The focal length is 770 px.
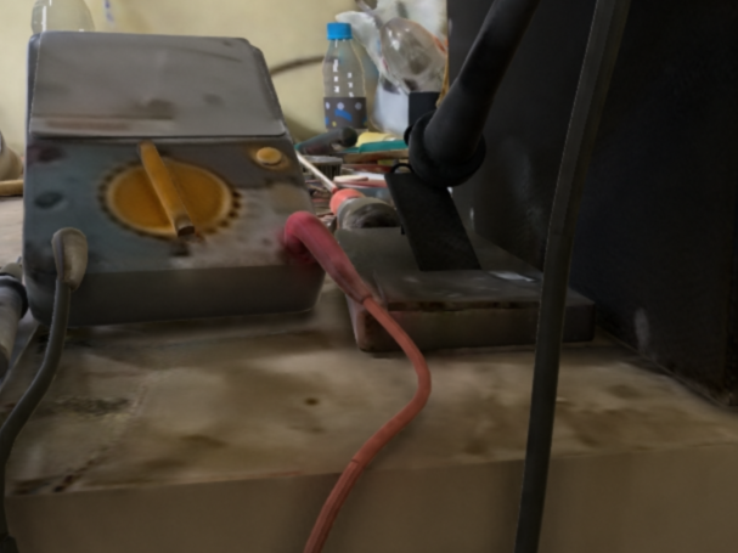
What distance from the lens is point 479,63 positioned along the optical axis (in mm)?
243

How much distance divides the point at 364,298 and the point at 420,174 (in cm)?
8.8

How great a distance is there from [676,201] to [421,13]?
0.756 meters

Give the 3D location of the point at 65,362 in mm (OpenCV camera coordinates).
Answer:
(-93, 26, 239)

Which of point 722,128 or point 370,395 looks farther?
point 370,395

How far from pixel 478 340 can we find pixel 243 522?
10.3 centimetres

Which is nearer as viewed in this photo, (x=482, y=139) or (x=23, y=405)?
(x=23, y=405)

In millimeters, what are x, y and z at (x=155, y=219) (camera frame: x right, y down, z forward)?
(-73, -20, 268)

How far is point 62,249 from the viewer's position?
224 millimetres

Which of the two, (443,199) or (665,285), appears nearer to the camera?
(665,285)

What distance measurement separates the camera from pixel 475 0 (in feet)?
1.187

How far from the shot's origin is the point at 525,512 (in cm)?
15.7

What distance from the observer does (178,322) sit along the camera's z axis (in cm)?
27.9

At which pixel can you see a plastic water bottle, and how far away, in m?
(345, 102), 0.905 m

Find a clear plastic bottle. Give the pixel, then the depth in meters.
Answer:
[61, 3], 0.826 meters

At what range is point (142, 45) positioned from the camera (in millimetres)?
339

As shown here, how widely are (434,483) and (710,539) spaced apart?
7.2 centimetres

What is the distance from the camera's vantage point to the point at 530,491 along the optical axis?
156mm

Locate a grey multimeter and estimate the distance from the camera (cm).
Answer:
(202, 127), 30.8 cm

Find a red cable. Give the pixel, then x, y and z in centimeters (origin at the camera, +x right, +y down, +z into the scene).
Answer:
[426, 388], at (1.5, 2.8, 19.4)

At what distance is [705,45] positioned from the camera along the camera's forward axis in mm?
191
